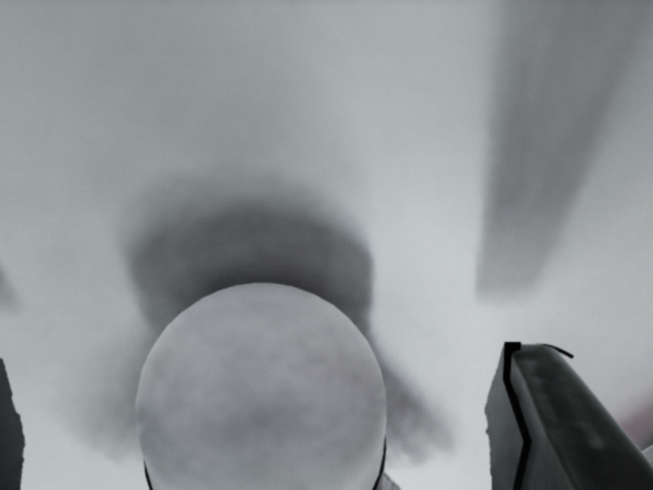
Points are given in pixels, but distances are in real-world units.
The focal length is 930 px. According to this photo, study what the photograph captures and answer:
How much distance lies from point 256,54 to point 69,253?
0.120 ft

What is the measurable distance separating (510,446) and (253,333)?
0.027m

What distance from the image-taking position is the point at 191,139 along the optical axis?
0.078 m

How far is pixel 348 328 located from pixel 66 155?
3.2cm

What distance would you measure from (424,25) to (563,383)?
3.8 cm

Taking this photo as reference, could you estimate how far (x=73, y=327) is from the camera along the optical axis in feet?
0.363

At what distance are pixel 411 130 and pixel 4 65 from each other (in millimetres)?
33

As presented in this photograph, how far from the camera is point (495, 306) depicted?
0.107 m

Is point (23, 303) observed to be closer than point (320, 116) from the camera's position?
No

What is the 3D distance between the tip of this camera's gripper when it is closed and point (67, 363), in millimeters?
33

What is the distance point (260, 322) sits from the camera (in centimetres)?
8.8

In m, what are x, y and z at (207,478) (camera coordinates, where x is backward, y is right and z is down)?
(-0.086, -0.011, 0.022)

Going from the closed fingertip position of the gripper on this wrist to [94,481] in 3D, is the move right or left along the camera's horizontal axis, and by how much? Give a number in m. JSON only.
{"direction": "left", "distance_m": 0.034}

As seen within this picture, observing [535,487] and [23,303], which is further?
[23,303]

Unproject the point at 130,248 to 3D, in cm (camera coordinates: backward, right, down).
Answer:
(-9.4, -2.0, 0.0)

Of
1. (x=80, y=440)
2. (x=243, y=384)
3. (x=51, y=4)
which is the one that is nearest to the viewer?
(x=51, y=4)

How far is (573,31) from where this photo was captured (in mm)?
67

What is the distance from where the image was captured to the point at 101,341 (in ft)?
0.375

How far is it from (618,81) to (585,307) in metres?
0.041

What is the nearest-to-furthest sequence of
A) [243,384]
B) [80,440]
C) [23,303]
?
[243,384]
[23,303]
[80,440]

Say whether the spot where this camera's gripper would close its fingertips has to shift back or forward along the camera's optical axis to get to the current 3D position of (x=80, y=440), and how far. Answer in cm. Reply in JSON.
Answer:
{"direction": "forward", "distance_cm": 4.8}

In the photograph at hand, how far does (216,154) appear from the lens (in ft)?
0.264

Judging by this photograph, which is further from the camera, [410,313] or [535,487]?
[410,313]

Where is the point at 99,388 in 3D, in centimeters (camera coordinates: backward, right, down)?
(-12.8, -3.1, 2.0)

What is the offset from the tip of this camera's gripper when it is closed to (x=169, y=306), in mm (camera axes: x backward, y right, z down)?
(-7, -10, -9)

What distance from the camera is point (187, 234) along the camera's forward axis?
9.2cm

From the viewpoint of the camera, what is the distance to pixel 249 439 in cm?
8.4
